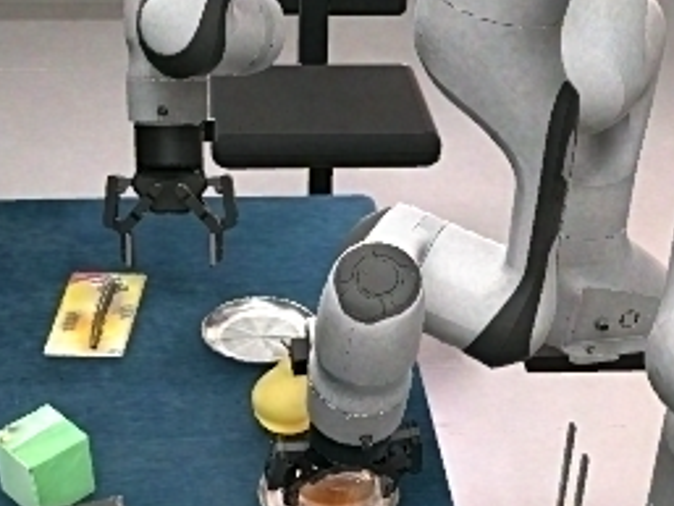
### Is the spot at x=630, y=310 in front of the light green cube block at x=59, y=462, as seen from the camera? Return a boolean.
false

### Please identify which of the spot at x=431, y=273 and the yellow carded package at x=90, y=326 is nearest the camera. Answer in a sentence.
Between the spot at x=431, y=273 and the yellow carded package at x=90, y=326, the one more in the foreground is the spot at x=431, y=273.

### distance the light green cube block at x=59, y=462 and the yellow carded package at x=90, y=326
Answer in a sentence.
Measured in 3D, the distance from the light green cube block at x=59, y=462 to the yellow carded package at x=90, y=326 is 0.30 m.

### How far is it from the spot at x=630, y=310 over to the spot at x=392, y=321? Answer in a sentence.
The segment joining the spot at x=630, y=310 and the spot at x=392, y=321 has a length of 0.58 m.

